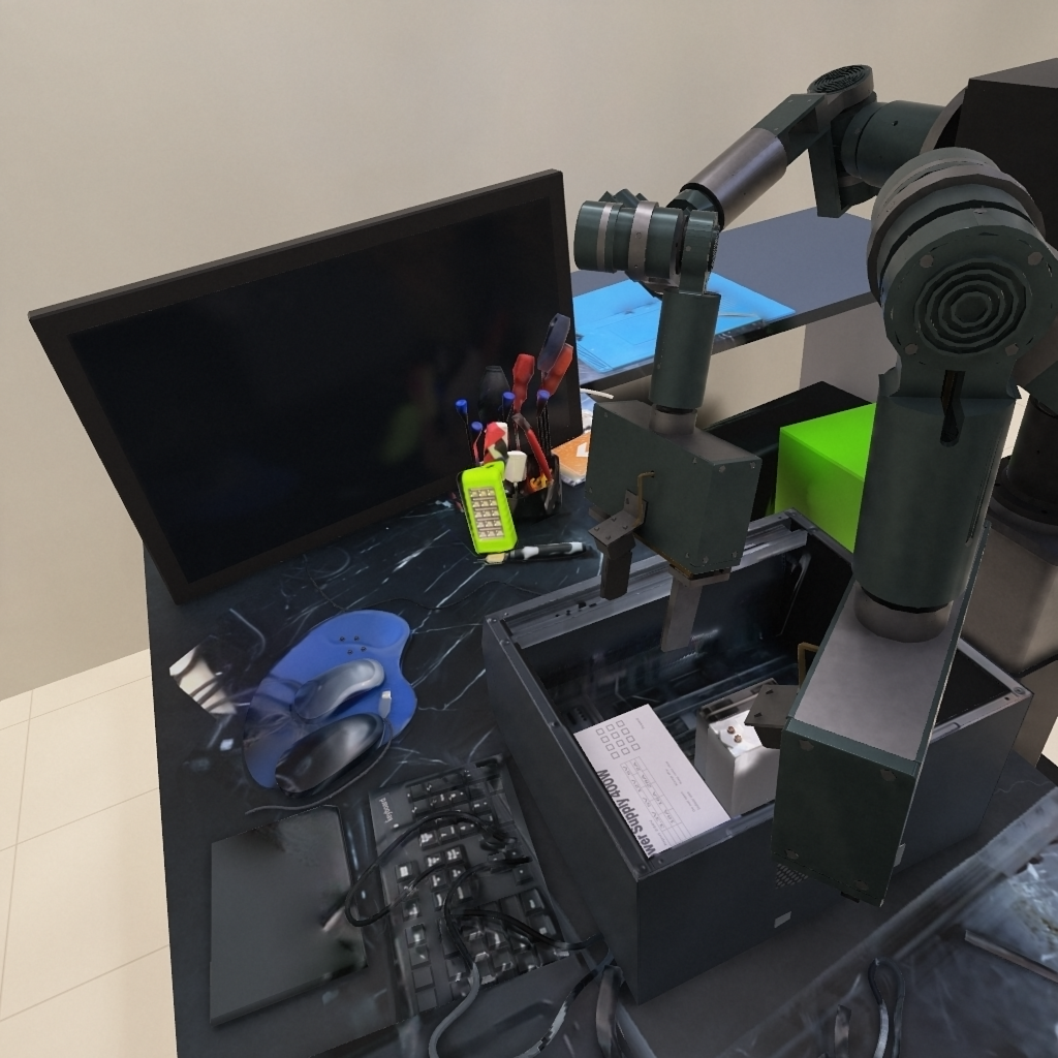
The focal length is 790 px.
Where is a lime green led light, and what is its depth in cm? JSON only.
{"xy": [485, 530], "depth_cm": 115.4}
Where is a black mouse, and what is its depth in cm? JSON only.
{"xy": [297, 778], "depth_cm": 86.3}
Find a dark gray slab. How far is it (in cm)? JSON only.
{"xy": [271, 923], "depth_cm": 74.3}
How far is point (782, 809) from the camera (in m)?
0.301
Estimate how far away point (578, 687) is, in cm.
88.2
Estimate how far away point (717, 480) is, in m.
0.531
